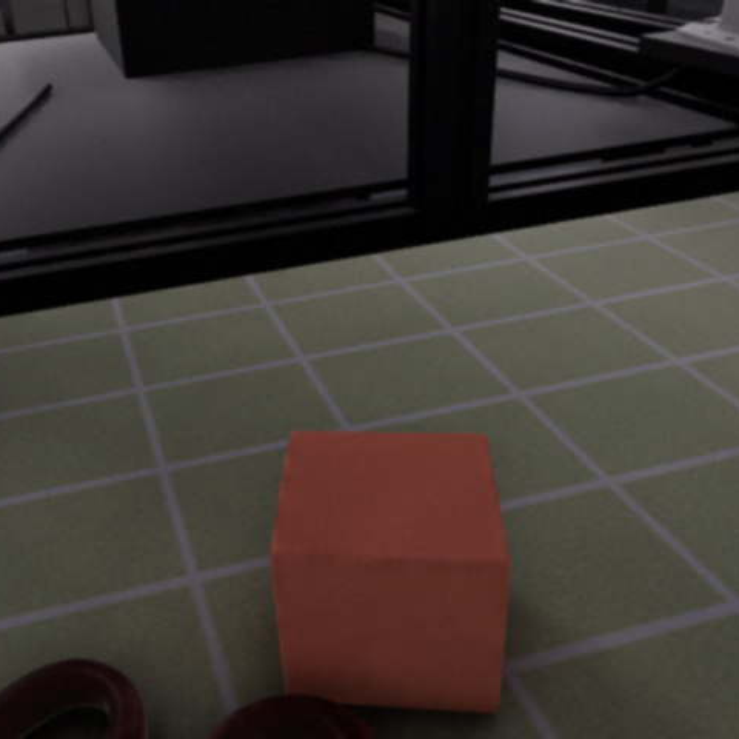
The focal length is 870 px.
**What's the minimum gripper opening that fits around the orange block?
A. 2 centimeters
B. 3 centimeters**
B

